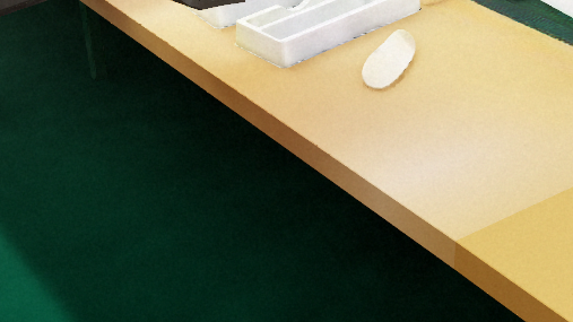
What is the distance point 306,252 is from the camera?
89.84 inches

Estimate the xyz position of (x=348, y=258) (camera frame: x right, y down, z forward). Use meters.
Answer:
(0.134, 0.210, 2.259)

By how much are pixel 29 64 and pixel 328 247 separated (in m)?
1.302

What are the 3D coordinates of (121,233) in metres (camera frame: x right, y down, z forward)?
(-0.377, 0.165, 2.373)

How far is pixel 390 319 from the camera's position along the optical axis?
6.836ft

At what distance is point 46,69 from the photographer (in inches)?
122.32

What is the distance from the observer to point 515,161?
1163 mm

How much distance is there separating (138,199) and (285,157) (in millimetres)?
388

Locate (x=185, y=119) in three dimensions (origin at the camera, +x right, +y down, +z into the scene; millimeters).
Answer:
(-270, -112, 2810)

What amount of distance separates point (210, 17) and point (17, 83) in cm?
168.3

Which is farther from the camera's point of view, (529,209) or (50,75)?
(50,75)

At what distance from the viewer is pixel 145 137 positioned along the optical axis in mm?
2739

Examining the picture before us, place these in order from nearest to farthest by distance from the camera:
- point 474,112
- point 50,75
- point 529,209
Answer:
1. point 529,209
2. point 474,112
3. point 50,75

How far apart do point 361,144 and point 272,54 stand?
238mm

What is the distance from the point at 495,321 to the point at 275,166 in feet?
2.440

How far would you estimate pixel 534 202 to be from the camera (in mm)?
1094

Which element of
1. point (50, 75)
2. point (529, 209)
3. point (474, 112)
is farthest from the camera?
point (50, 75)

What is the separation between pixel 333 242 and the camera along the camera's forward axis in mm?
2310

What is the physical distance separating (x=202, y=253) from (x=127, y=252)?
0.171 m

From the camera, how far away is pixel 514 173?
3.748 ft

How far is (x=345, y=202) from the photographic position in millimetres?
2439
